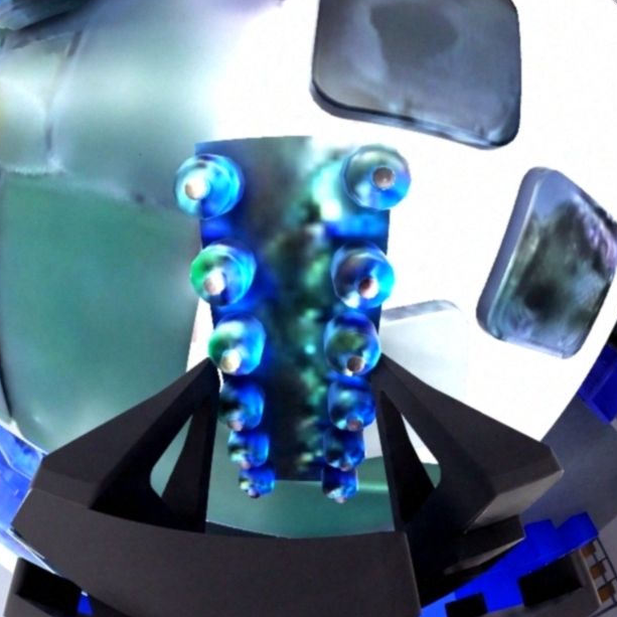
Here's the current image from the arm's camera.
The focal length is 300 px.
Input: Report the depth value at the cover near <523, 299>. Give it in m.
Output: 0.157 m
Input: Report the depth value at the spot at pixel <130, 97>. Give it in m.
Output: 0.128 m
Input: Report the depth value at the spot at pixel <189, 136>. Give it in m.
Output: 0.141 m
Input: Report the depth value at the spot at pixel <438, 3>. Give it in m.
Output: 0.091 m
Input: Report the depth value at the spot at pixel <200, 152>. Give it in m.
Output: 0.083 m
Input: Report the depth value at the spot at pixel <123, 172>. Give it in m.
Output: 0.148 m
